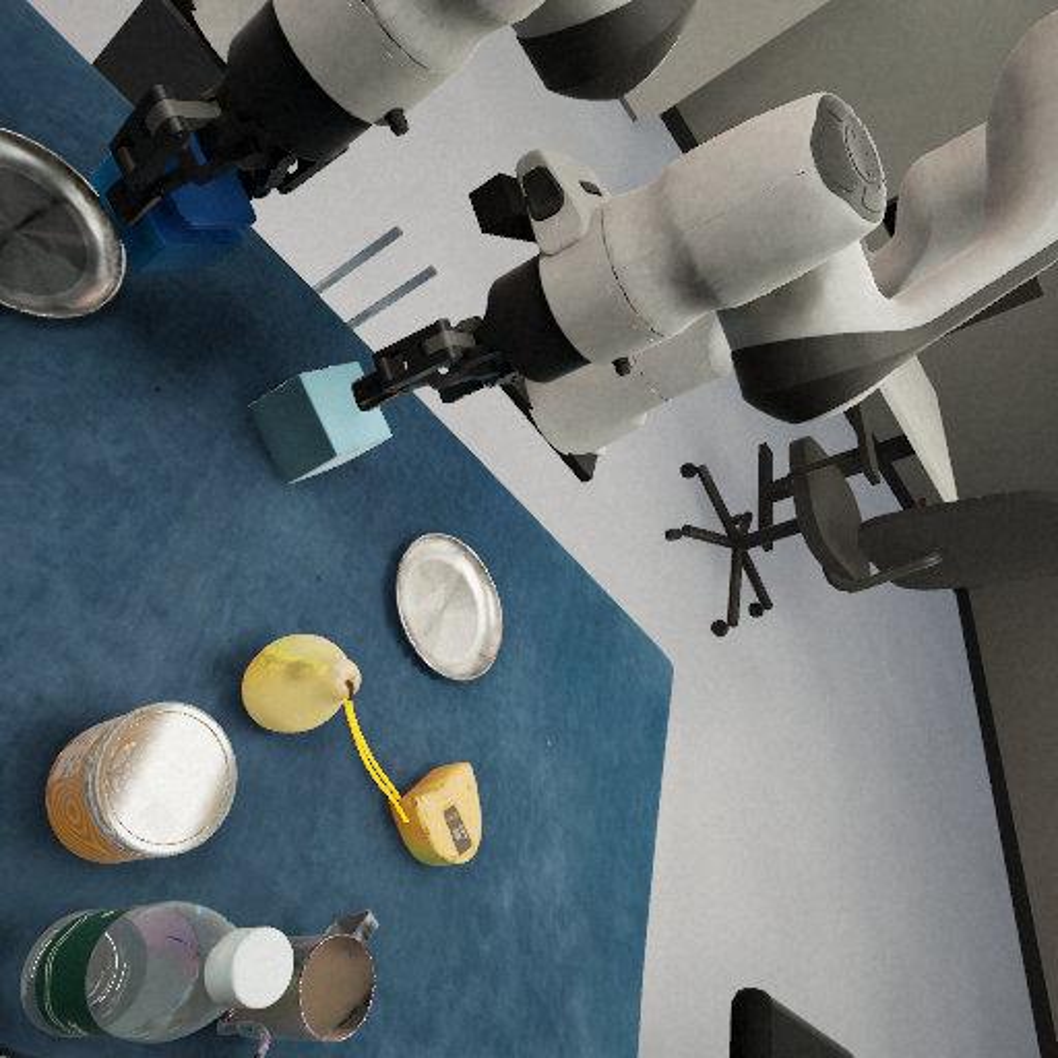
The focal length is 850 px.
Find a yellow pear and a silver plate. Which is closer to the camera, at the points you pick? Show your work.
Yellow pear: at (282, 695), depth ≈ 56.1 cm
Silver plate: at (461, 623), depth ≈ 79.6 cm
Compare the depths: 56.1 < 79.6
Answer: yellow pear
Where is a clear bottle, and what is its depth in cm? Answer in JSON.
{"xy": [94, 980], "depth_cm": 39.3}
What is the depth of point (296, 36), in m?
0.40
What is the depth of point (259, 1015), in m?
0.49
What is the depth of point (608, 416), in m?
0.98
